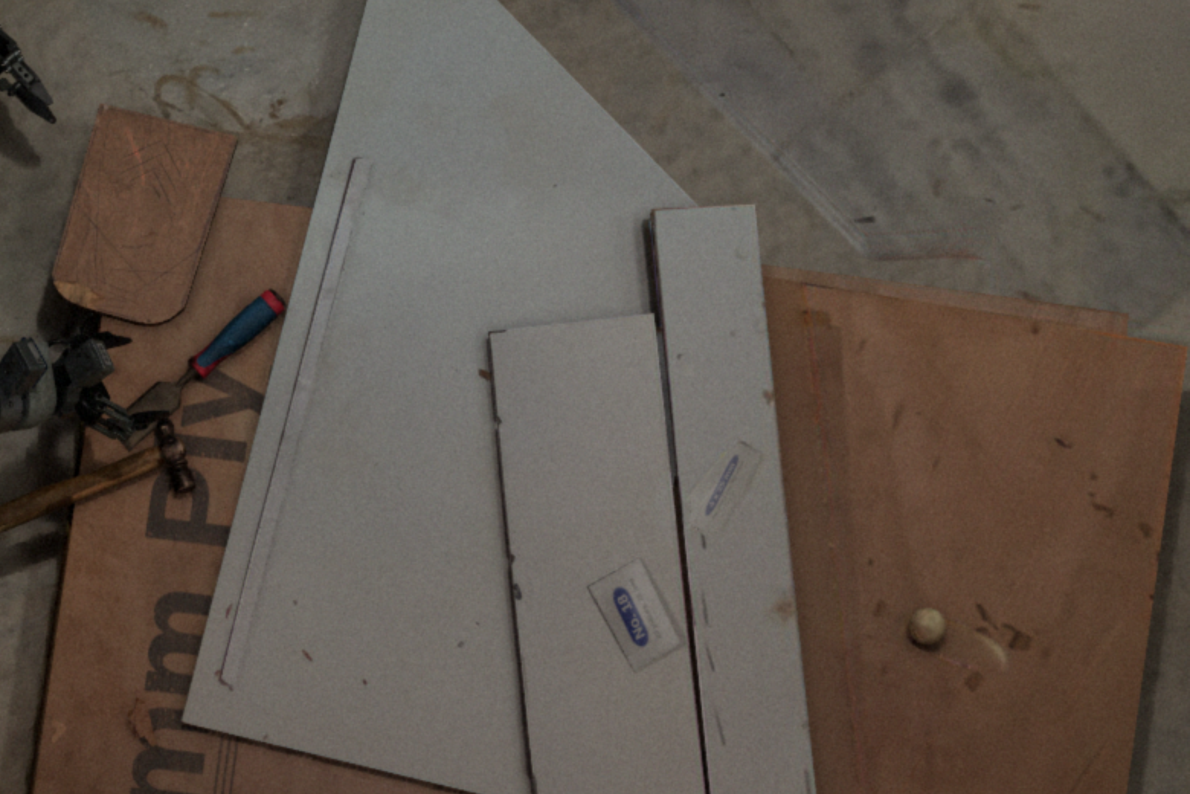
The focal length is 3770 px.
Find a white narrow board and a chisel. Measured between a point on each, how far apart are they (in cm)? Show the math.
White narrow board: at (728, 605), depth ≈ 440.9 cm
Chisel: at (220, 351), depth ≈ 449.0 cm
Gap in the image plane ≈ 66.8 cm
Depth gap = 449.0 − 440.9 = 8.1 cm
Total distance = √(gap in the image plane² + depth gap²) = √(66.8² + 8.1²) = 67.3 cm
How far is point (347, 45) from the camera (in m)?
4.75
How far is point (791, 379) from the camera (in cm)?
450.7
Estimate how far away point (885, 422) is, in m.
4.50
